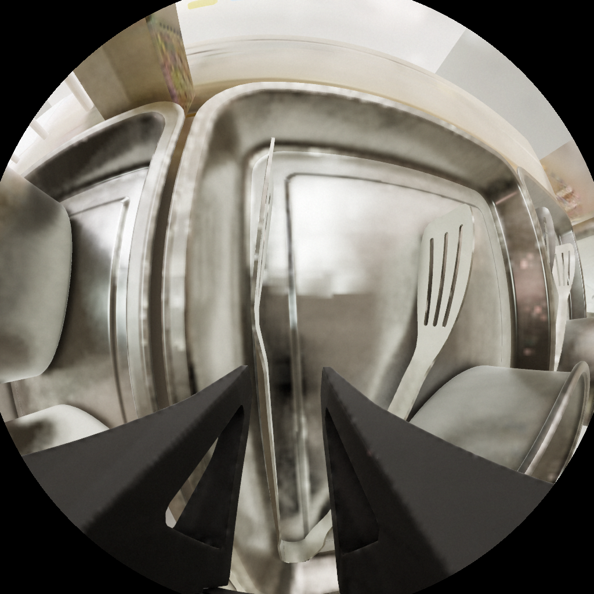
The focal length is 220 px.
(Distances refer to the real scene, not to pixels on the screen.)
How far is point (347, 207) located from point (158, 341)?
13.9 cm

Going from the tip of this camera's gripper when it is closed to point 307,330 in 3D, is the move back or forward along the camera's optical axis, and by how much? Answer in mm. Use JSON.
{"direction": "forward", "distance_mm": 38}

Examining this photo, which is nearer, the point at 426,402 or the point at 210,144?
the point at 210,144

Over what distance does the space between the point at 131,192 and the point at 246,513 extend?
0.720 ft

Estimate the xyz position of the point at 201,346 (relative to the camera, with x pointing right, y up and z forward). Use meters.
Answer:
(-0.037, -0.019, 0.078)

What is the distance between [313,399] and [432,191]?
0.18 meters

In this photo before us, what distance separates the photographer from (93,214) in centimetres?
10.6

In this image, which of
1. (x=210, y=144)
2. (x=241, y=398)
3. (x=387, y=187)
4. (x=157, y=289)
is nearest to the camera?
(x=241, y=398)

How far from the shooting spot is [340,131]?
12.0cm

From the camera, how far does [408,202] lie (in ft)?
0.44

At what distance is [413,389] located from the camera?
95 millimetres

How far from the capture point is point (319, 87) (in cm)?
9.4

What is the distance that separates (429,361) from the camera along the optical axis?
0.09 metres

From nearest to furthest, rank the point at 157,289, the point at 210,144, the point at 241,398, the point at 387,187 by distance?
the point at 241,398
the point at 210,144
the point at 157,289
the point at 387,187

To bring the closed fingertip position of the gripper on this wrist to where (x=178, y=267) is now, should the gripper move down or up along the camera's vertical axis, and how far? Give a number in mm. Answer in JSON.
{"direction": "up", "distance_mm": 42}

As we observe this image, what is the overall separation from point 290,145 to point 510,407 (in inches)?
8.02

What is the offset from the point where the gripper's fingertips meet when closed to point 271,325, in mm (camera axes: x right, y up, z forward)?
(-10, 16, 38)

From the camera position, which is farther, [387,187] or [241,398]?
[387,187]

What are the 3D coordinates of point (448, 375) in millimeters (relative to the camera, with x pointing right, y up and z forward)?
(106, -55, 122)

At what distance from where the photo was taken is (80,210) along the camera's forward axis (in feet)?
0.35

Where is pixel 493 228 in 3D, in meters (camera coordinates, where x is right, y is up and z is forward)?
(0.195, 0.068, 0.148)

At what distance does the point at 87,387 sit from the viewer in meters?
0.09

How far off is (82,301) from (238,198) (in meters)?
0.13

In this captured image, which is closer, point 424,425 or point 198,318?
point 198,318

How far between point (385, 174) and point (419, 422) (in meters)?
0.17

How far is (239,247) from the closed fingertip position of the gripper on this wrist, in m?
0.07

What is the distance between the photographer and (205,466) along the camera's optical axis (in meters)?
0.07
